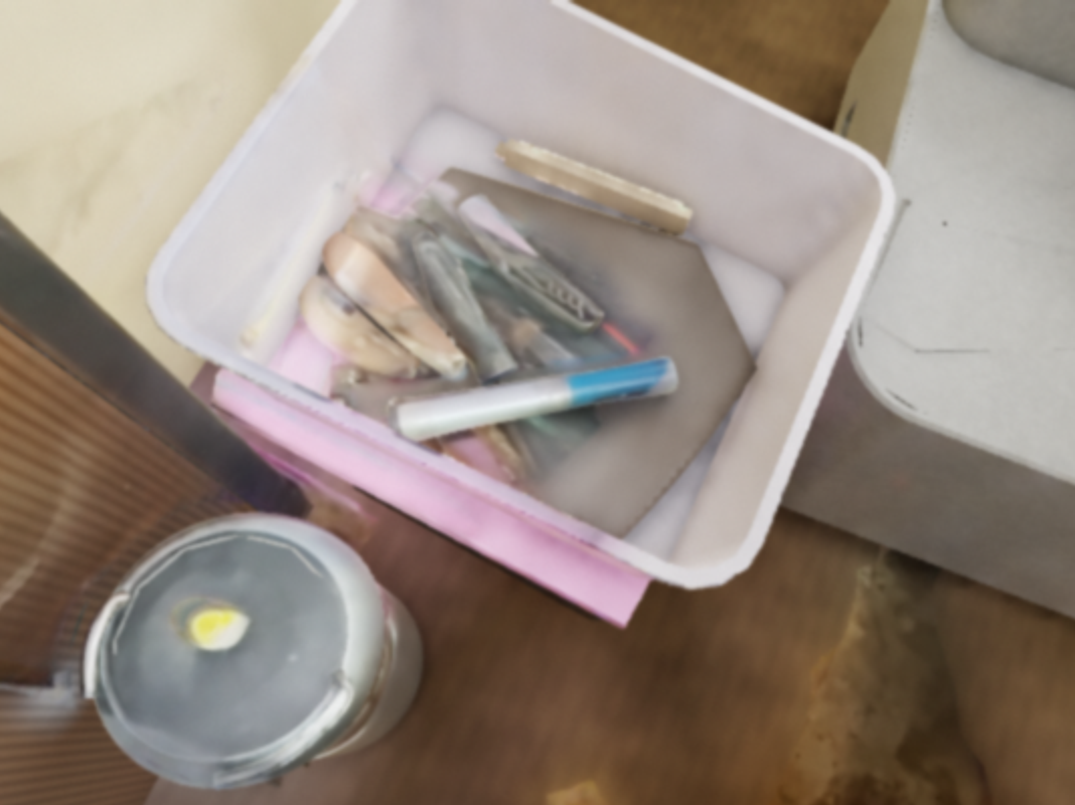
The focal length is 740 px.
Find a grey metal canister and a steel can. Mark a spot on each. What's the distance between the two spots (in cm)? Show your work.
Grey metal canister: at (226, 651), depth ≈ 32.4 cm
Steel can: at (363, 689), depth ≈ 33.8 cm
Difference in the image plane ≈ 6.0 cm
Depth difference = 33.8 − 32.4 = 1.4 cm
Straight-line distance = √(difference in the image plane² + depth difference²) = √(6.0² + 1.4²) = 6.2 cm
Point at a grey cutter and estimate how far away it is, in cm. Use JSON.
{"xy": [500, 244], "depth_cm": 44.8}
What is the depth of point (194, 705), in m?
0.32
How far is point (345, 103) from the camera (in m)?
0.42
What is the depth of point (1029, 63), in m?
0.48
